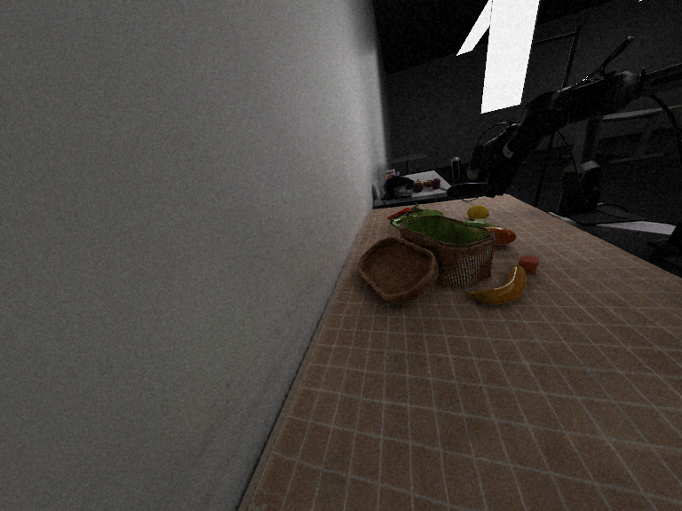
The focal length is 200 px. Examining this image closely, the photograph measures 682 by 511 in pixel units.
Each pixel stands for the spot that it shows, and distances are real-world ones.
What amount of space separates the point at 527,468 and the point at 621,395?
0.610 ft

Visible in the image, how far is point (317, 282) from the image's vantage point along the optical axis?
0.561 m

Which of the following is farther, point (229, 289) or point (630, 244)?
point (630, 244)

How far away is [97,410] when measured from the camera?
0.521ft

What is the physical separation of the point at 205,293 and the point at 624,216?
1.237 meters

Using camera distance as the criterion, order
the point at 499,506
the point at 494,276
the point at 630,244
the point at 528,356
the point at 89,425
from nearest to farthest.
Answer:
1. the point at 89,425
2. the point at 499,506
3. the point at 528,356
4. the point at 494,276
5. the point at 630,244

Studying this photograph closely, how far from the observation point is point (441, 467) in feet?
0.829

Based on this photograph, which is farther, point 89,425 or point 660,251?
point 660,251

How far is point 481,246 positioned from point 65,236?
2.101 ft

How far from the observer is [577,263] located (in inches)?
20.60

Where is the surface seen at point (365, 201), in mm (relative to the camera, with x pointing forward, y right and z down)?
(1360, 168, -370)

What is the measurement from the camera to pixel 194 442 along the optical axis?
0.227 metres

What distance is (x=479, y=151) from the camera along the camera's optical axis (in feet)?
1.697

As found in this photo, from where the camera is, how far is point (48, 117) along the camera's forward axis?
5.69 inches

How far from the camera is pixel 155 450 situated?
19.3 cm

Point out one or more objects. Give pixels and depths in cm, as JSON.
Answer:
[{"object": "yellow banana", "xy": [519, 284], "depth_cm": 45.5}, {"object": "brown woven basket", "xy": [470, 258], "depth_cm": 48.7}]

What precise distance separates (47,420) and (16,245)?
0.122 metres

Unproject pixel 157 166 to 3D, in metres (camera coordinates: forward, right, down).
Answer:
(0.208, -0.193, -0.094)
